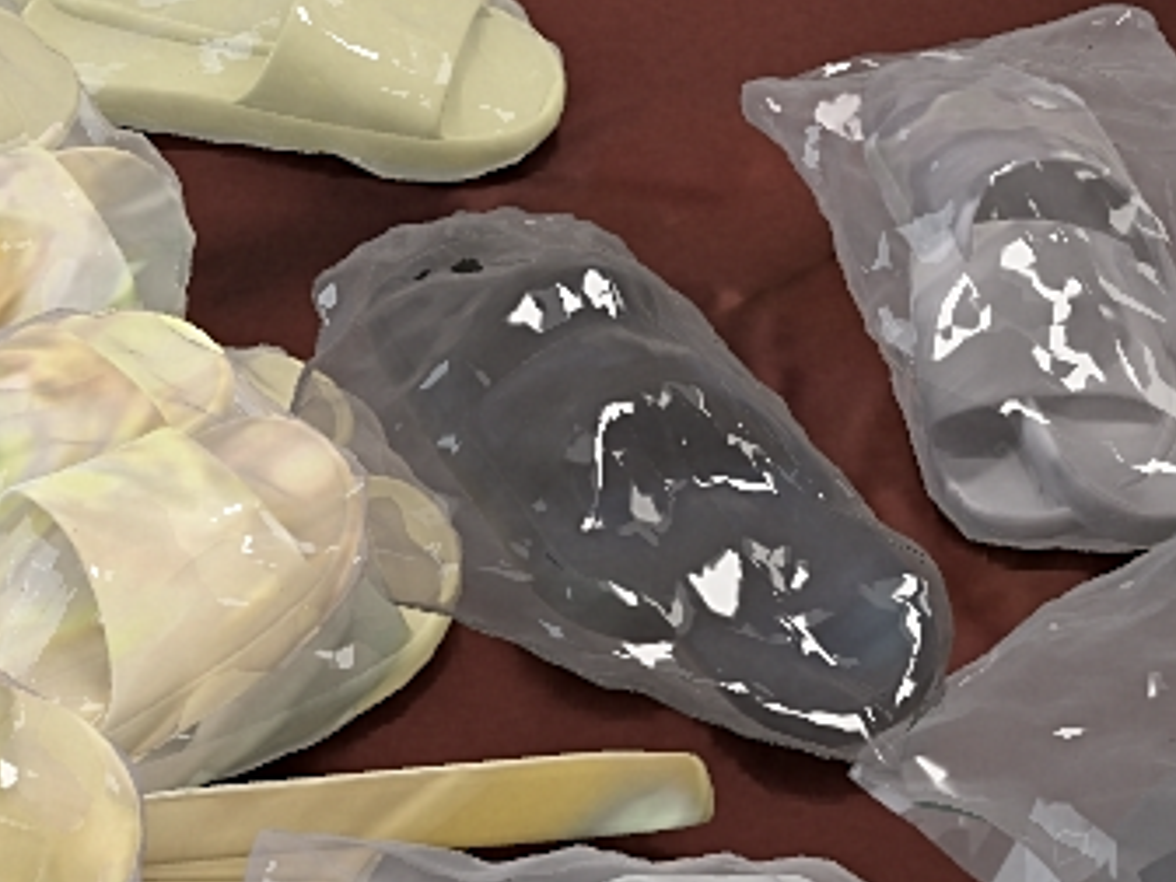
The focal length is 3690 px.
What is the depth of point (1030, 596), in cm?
144.1
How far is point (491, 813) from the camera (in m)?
1.28
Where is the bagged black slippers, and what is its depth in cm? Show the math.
Location: (460, 383)
Edges: (480, 629), (752, 376)
Size in pixels = sqrt((752 - 480)**2 + (629 - 376)**2) = 371 px
Real size ~ 15.1 cm
Depth = focal length * real size / size in pixels = 3690 * 15.1 / 371 = 150.2 cm
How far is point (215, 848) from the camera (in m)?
1.29
